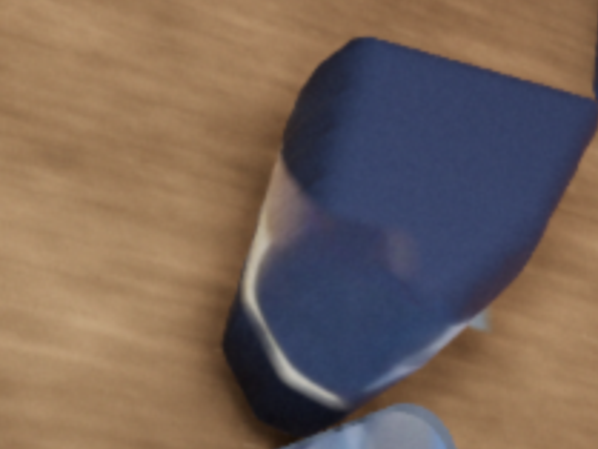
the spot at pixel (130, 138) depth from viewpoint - 42.3 centimeters
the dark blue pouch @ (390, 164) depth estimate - 38.9 centimeters
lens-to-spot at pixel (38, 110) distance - 41.6 centimeters
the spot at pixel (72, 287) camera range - 39.2 centimeters
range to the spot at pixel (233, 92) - 44.7 centimeters
